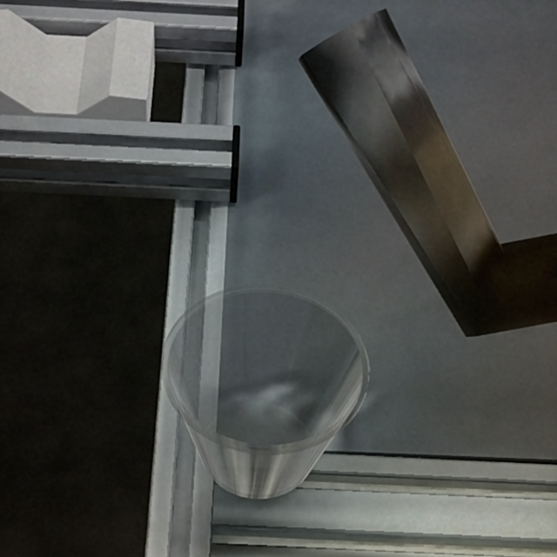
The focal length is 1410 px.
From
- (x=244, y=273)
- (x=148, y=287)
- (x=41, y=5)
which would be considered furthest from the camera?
(x=148, y=287)

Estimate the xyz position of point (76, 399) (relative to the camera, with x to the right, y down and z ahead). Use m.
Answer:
(-0.223, 0.134, 1.552)

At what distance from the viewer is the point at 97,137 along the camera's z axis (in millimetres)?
748

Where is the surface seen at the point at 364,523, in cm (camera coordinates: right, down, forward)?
(3.9, 11.3, 64.9)

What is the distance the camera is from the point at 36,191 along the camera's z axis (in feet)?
2.46

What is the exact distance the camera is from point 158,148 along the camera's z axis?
750 mm

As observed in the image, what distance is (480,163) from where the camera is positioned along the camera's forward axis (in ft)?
2.58

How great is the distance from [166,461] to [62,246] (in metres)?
1.04

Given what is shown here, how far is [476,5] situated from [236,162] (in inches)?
8.62

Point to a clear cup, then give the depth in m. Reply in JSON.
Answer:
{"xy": [252, 401], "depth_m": 0.682}

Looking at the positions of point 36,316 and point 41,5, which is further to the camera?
point 36,316

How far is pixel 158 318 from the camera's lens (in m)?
1.62

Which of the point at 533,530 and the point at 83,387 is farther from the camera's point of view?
the point at 83,387

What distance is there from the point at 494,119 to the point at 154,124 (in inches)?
7.83

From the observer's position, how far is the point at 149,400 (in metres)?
1.56

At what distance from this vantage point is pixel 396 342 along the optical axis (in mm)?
712

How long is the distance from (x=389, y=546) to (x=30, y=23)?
1.170ft

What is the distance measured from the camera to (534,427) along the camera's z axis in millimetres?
687
